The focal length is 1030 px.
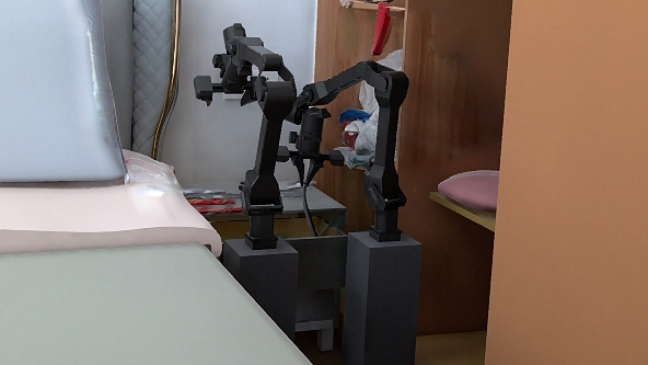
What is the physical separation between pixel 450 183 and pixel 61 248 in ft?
3.309

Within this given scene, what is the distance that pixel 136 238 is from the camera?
6.860 ft

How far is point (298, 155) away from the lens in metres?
2.701

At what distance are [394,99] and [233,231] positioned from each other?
678 mm

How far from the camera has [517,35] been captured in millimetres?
2036

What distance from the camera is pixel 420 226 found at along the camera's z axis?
9.085 ft

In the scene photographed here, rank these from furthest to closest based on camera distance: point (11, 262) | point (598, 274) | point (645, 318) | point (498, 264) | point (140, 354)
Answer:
point (498, 264)
point (11, 262)
point (598, 274)
point (645, 318)
point (140, 354)

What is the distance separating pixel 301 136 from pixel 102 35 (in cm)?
55.6

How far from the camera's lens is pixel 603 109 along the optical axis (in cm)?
177.7

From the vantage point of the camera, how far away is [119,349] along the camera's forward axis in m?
1.566

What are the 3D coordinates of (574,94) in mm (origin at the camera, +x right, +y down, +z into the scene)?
(459, -160, 1859)

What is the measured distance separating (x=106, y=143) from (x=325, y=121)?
88.6cm

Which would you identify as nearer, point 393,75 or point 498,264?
point 498,264

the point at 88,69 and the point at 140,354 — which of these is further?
the point at 88,69

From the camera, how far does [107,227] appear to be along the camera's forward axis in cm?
209.8

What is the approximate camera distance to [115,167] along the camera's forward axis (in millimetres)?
2388

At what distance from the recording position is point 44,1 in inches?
98.39

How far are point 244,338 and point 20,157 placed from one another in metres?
0.930

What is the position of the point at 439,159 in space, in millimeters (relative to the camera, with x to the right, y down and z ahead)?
(309, -61, 2741)

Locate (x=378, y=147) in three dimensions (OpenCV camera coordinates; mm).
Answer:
(133, -86, 2515)

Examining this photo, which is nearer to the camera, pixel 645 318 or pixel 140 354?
pixel 140 354

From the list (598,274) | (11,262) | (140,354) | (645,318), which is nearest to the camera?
(140,354)

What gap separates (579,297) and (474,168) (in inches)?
37.18
